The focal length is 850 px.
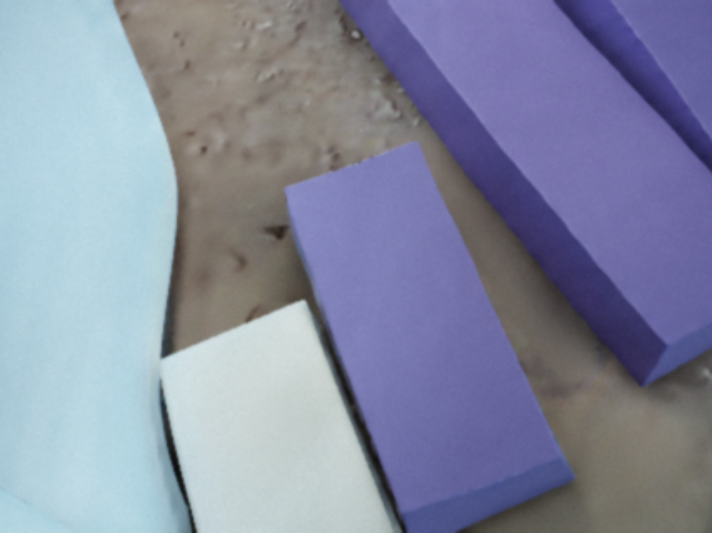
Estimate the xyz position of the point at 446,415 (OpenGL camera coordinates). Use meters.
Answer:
(0.052, -0.086, -0.486)

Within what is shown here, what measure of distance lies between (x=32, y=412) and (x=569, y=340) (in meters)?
0.339

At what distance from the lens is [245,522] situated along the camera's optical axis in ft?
1.534

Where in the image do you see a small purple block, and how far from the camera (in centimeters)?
(424, 388), 49.6 centimeters

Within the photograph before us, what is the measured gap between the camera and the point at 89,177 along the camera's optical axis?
551 millimetres

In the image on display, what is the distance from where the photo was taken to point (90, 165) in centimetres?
55.3

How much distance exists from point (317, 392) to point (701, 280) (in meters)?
0.240

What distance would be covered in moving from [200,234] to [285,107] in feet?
0.431

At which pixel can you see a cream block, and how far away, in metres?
(242,460), 0.486 metres

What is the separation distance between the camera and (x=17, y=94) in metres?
0.555

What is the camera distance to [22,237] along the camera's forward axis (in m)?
0.537

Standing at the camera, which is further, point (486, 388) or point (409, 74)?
point (409, 74)

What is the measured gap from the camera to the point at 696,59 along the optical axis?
0.568m

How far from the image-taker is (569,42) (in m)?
0.614

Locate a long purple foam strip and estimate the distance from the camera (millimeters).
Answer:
[644, 189], 546 millimeters

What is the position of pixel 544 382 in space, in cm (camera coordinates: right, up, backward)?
(12.3, -7.6, -55.2)

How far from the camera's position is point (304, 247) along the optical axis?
1.809 feet

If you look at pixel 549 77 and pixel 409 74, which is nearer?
pixel 549 77

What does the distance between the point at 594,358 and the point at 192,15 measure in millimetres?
456

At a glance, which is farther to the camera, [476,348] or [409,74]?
[409,74]
